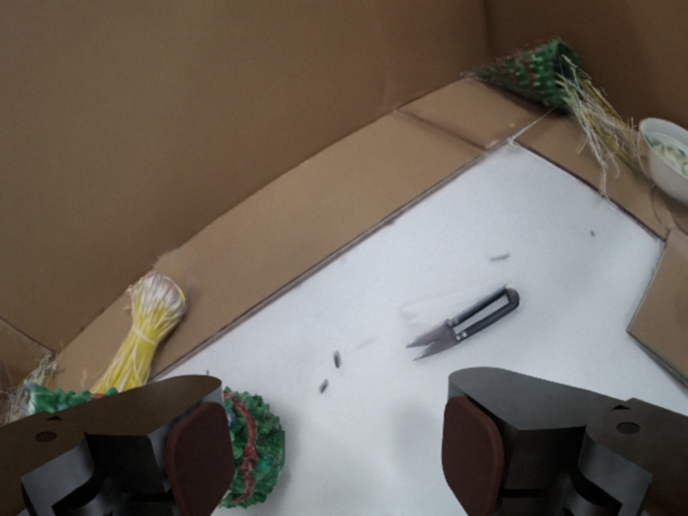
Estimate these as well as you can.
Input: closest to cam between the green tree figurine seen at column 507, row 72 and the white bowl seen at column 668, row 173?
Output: white bowl
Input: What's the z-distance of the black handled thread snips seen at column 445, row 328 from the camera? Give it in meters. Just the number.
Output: 0.219
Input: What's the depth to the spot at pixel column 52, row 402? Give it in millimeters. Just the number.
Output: 80
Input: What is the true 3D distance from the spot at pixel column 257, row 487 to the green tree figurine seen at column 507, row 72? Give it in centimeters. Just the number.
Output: 54.7
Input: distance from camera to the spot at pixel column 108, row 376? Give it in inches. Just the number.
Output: 9.7
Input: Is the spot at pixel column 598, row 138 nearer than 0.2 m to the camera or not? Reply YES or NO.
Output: NO
